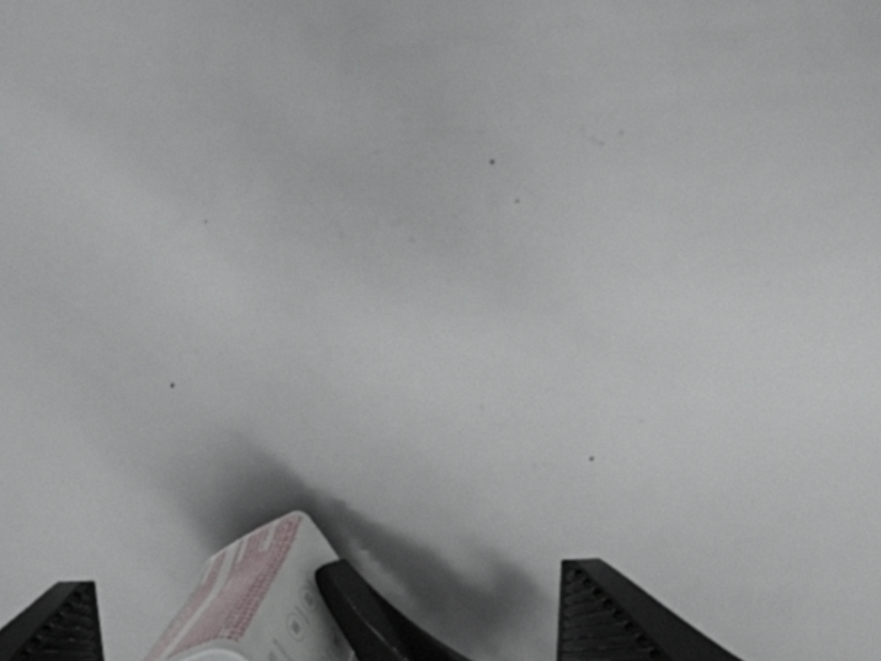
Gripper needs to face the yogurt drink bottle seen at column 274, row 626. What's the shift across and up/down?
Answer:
Left 20 millimeters, then down 85 millimeters.
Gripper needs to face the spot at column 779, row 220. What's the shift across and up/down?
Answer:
Right 149 millimeters, then up 45 millimeters.
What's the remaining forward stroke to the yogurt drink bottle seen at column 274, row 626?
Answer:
Approx. 118 millimeters.
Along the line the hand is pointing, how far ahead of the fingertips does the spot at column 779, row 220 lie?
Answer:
Approx. 149 millimeters.
